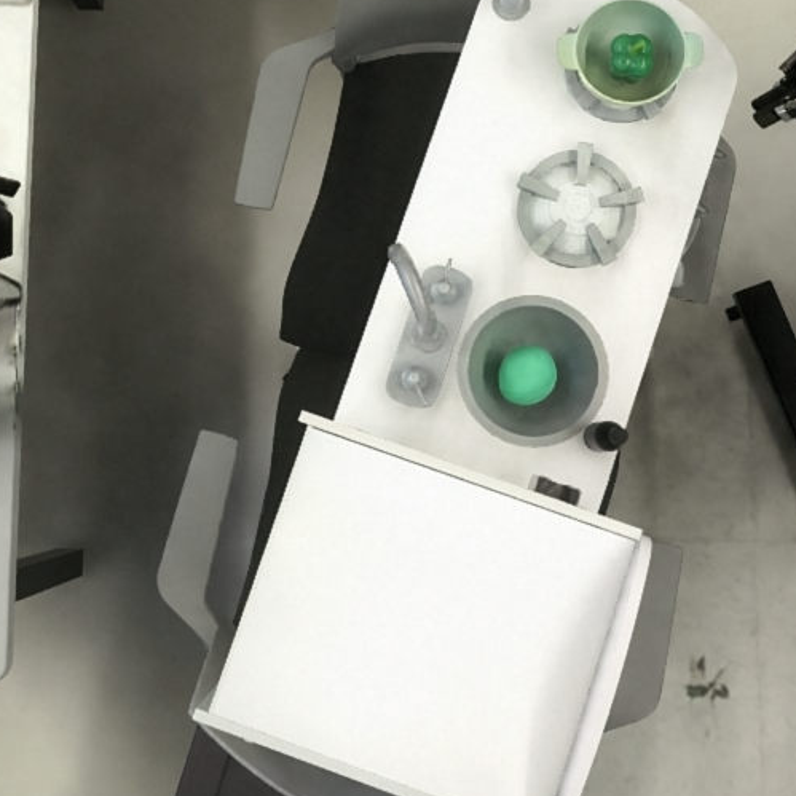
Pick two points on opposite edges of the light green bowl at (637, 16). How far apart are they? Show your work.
Actual size ≈ 12.2 cm
Edge pixels: (587, 87), (671, 15)
Size in the image = √((671 - 587)² + (87 - 15)²) = 111 px
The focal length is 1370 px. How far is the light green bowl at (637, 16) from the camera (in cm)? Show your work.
Depth = focal length × actual size / size in the image = 1370 × 12.2 / 111 = 150.6 cm
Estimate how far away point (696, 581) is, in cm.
231.5
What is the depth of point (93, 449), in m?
2.360
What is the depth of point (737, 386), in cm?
236.6
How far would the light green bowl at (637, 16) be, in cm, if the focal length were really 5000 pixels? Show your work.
Depth = focal length × actual size / size in the image = 5000 × 12.2 / 111 = 549.5 cm
